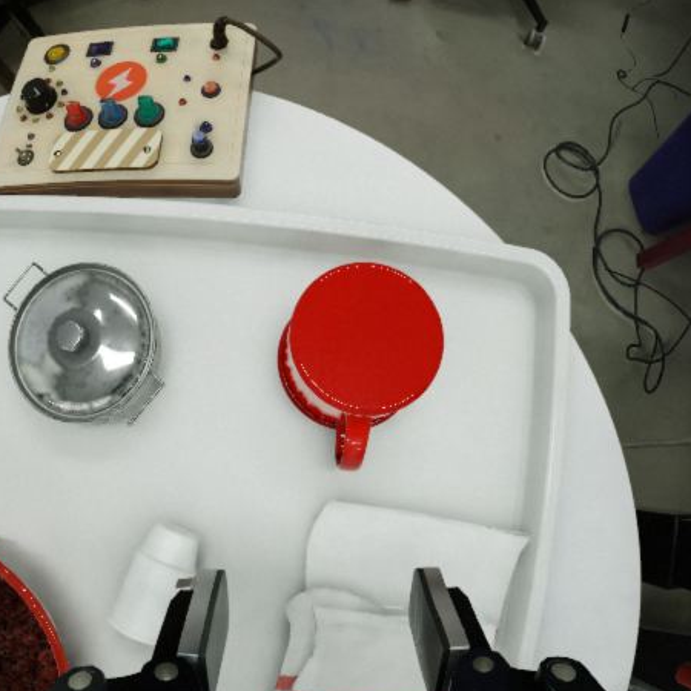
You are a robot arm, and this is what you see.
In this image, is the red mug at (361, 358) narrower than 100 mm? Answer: yes
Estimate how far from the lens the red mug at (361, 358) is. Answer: The z-distance from the camera to the red mug at (361, 358) is 265 mm.
